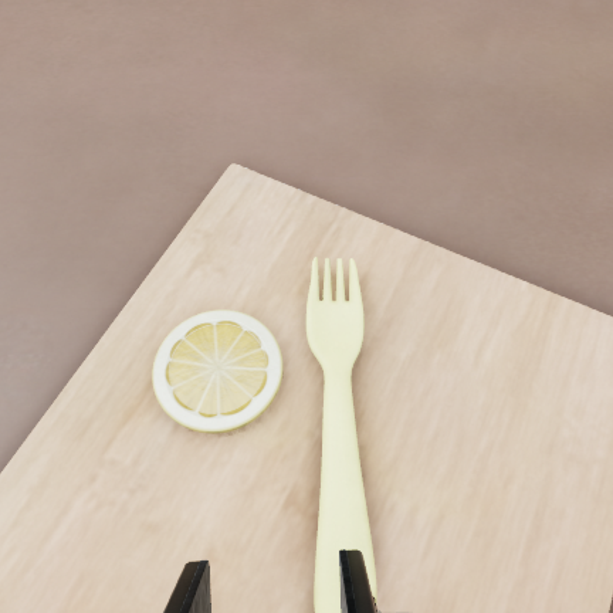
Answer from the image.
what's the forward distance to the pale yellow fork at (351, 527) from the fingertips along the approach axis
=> Approx. 0.060m.
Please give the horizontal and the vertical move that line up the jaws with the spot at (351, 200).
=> Right by 0.034m / up by 0.136m.
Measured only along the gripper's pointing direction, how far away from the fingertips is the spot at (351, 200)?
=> Approx. 0.162m.
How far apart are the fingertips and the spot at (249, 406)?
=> Approx. 0.095m.
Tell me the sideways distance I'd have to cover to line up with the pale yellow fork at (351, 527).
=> Right by 0.026m.
